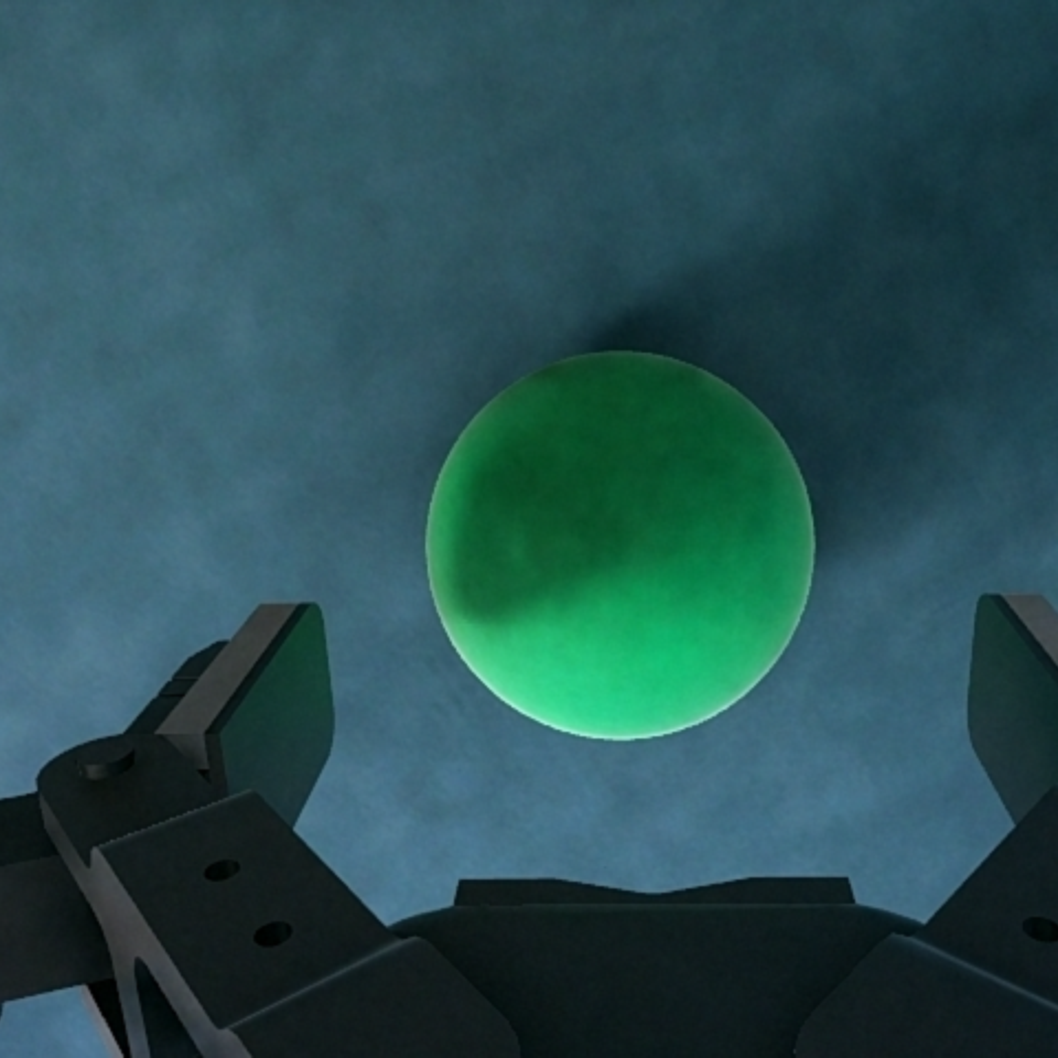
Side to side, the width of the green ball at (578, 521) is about 2.4 inches.
